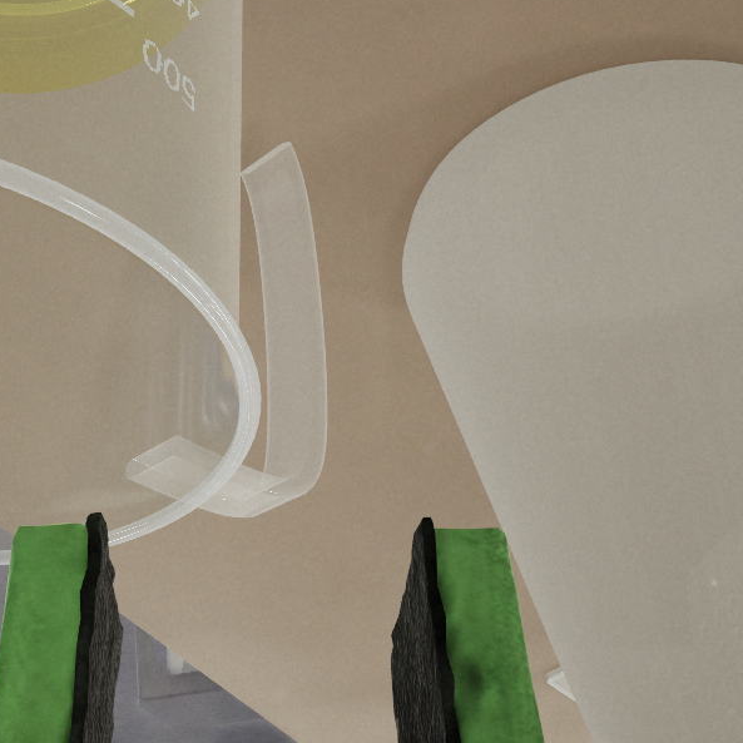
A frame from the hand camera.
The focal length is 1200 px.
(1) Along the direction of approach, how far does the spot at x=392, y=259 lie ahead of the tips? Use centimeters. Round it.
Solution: 15 cm along the approach axis.
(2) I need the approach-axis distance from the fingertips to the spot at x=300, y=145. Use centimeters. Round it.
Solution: 15 cm or so.
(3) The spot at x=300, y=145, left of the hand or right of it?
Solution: Confirmed: right.
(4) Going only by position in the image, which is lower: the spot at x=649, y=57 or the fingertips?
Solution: The fingertips are lower in the image.
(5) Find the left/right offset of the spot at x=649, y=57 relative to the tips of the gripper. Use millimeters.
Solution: Should be 81 mm to the right.
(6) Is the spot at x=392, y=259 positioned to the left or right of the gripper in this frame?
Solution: Right, that's it.
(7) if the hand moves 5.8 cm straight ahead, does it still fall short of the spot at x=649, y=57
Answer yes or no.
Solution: Yes.
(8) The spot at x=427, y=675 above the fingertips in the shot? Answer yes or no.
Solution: No.
